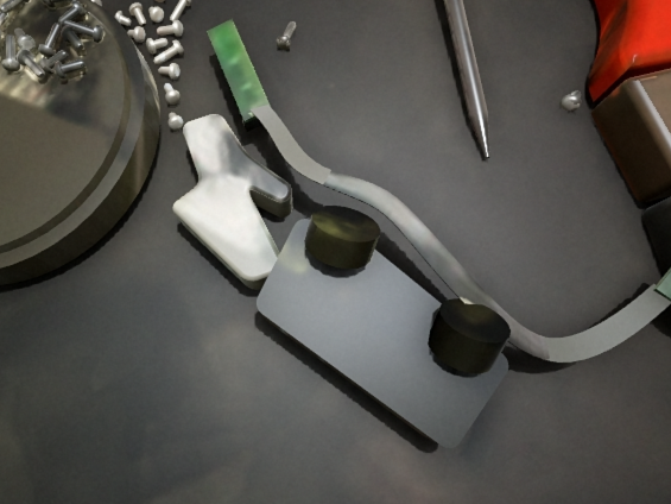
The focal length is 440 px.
How far away from the viewer does the spot at <86, 227> sit?
0.115 meters
distance camera the spot at <649, 11>
0.141 meters
How do the spot at <641, 58> and the spot at <348, 372> compare, which is closer to the camera?
the spot at <348, 372>
In three-dimensional space, how far apart are the spot at <641, 58> and the spot at <649, 11>?
0.017 meters
